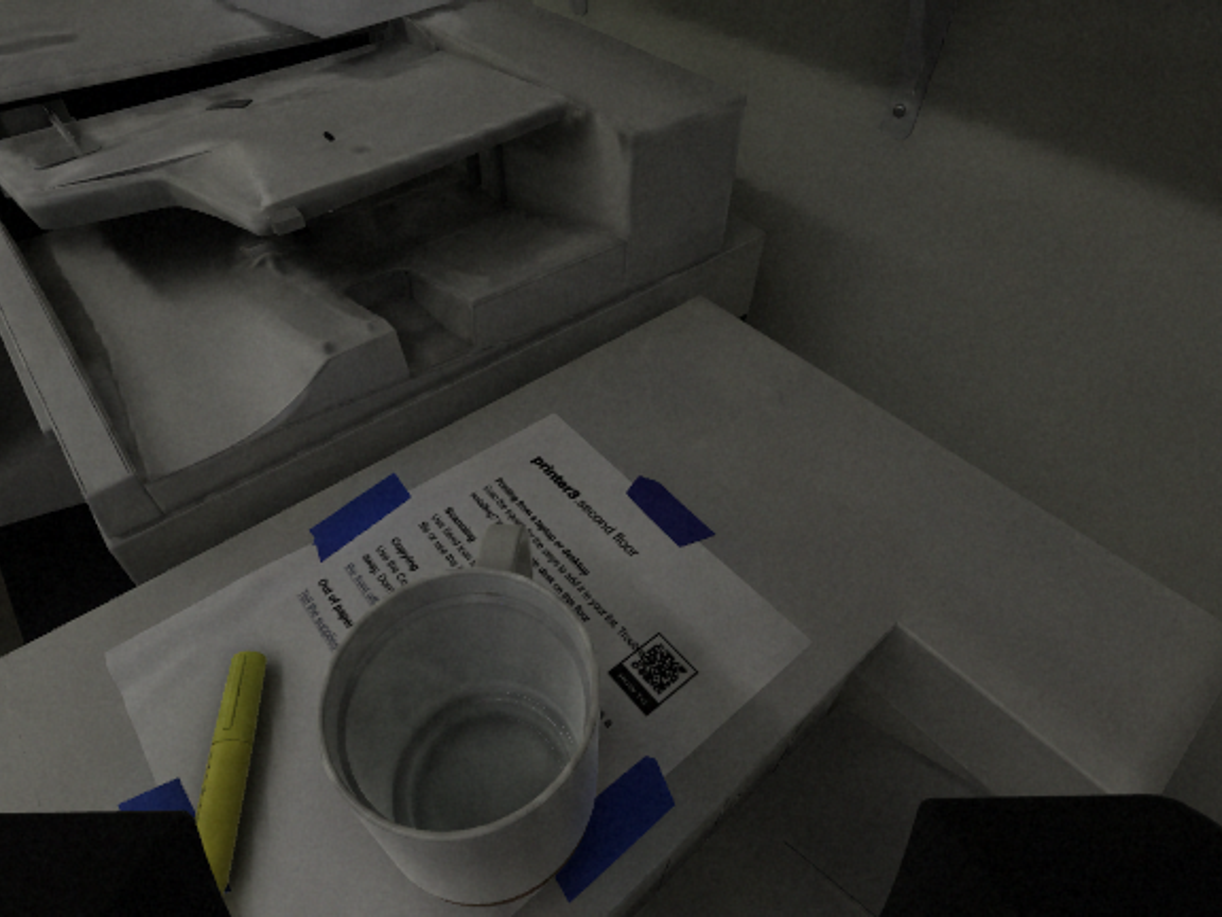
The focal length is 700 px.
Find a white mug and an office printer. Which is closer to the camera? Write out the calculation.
White mug: at (480, 771), depth ≈ 29.5 cm
Office printer: at (158, 285), depth ≈ 51.0 cm
Comparison: 29.5 < 51.0
Answer: white mug
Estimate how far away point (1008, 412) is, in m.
0.61
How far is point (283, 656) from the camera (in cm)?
34.6
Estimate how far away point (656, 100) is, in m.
0.48
